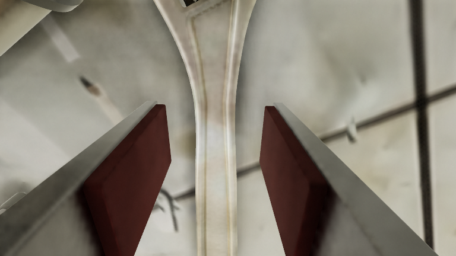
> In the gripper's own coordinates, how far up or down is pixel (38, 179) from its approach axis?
The gripper's vertical error to pixel (38, 179), expressed in its own frame, is 31mm down.
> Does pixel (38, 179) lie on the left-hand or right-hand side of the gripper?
To bring the tool in line with pixel (38, 179), nudge it left.
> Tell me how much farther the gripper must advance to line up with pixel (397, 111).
The gripper's remaining advance to be level with pixel (397, 111) is 15mm.
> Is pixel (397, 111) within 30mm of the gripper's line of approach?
nope
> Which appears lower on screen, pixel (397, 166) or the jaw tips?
In the shot, pixel (397, 166) appears lower than the jaw tips.
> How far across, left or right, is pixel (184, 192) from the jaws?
Taken left-right from the claw, pixel (184, 192) is located 17mm to the left.
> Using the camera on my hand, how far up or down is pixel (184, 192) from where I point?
The up/down move of the end effector in its own frame that lines it up with pixel (184, 192) is 41mm down.
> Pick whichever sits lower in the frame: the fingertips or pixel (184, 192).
Pixel (184, 192) is lower in the frame.
